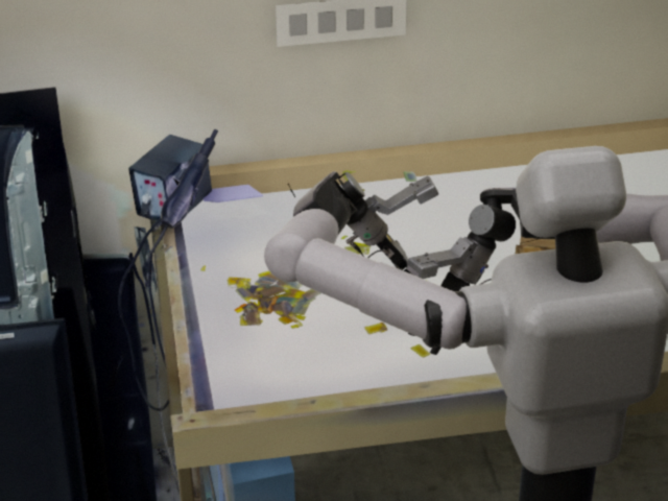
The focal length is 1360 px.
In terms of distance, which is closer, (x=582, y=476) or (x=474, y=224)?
(x=582, y=476)

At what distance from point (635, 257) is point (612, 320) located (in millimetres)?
147

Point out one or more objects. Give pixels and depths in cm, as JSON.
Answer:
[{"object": "lavender sheet", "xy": [218, 195], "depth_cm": 305.3}, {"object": "hot air gun handle", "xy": [182, 201], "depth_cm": 288.1}]

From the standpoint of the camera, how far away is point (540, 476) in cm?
236.2

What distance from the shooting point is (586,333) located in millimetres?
2107

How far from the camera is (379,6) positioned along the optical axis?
3033 millimetres

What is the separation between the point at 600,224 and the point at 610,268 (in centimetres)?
9.4

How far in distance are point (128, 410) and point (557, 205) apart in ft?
5.335

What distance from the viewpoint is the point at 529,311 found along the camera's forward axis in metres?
2.101

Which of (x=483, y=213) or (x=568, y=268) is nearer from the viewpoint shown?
(x=568, y=268)

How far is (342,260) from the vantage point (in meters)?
2.225

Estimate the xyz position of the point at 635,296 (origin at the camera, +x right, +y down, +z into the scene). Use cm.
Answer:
(47.0, 7.3, 211.9)

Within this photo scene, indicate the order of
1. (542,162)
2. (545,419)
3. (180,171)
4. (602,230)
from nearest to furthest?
(542,162)
(545,419)
(602,230)
(180,171)

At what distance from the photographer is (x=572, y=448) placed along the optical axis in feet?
7.504

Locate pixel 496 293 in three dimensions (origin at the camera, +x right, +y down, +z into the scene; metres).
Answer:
(0.258, 0.069, 2.156)

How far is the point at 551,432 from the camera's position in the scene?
2255 mm

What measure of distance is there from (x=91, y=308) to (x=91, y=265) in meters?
0.102

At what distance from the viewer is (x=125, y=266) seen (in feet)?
10.433
